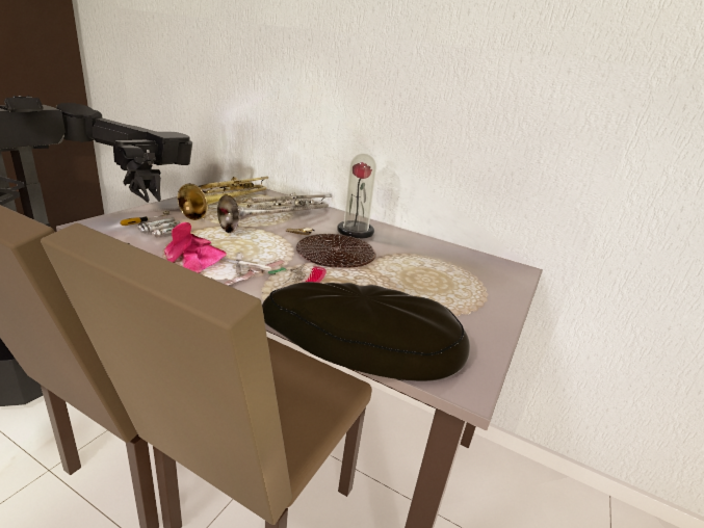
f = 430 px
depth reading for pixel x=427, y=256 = 139 centimetres
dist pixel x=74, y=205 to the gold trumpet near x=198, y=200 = 122 centimetres
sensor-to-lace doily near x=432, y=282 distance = 122 centimetres
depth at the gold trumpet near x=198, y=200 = 147 centimetres
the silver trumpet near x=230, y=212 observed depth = 139 centimetres
